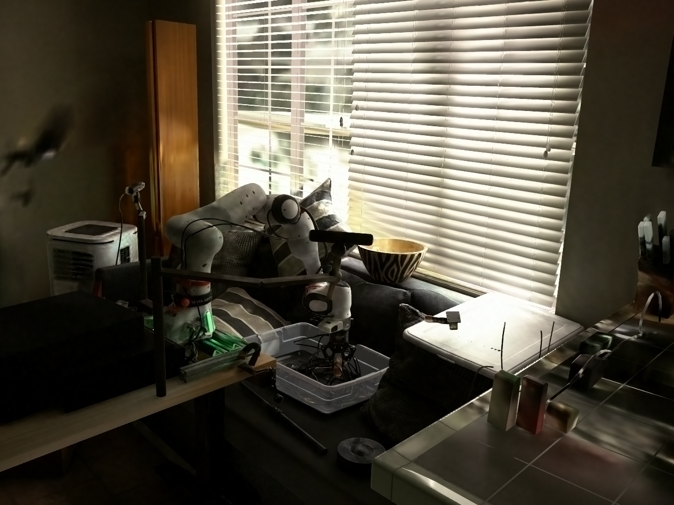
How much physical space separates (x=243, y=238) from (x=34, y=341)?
5.063ft

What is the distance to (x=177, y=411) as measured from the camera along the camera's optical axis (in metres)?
2.706

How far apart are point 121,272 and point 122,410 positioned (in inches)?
62.44

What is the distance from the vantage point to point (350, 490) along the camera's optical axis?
6.055 ft

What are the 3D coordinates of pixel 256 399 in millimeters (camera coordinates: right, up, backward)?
(-301, -548, -2332)

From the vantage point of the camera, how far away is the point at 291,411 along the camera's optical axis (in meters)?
2.296

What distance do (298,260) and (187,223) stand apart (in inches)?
35.93

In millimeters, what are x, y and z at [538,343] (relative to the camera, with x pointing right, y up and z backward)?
(673, -305, -2091)

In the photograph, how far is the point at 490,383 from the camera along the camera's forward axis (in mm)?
2028

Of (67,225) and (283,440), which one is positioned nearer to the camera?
(283,440)

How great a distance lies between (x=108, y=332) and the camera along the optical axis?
1781 mm

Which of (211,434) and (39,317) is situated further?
(211,434)

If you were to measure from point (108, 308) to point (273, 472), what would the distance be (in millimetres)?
768

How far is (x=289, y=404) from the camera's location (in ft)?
7.703

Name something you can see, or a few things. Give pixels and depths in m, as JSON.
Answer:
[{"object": "black rod", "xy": [273, 408], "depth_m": 2.240}, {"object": "zebra patterned wooden bowl", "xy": [398, 264], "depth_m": 2.640}]

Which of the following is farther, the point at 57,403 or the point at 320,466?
the point at 320,466

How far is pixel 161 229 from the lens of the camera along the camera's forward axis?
381.3cm

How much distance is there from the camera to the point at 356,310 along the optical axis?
2.601 metres
